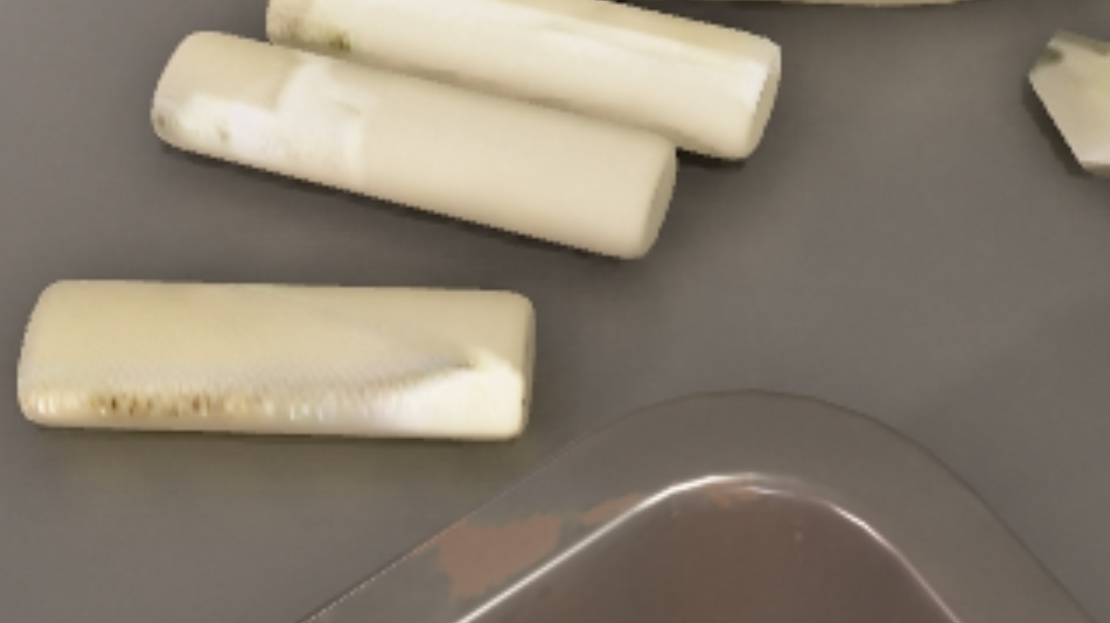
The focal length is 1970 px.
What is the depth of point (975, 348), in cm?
28.3
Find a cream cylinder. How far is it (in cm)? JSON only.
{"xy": [348, 372], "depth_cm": 27.1}
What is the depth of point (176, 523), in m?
0.276
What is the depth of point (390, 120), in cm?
29.6
